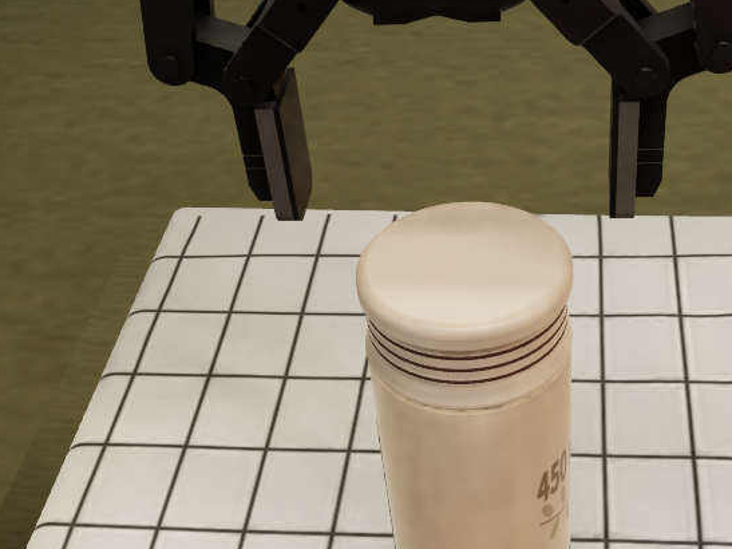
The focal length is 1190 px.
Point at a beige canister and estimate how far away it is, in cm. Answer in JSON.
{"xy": [477, 546], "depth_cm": 39.3}
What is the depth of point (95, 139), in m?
2.182
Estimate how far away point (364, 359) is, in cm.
58.6
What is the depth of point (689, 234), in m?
0.639
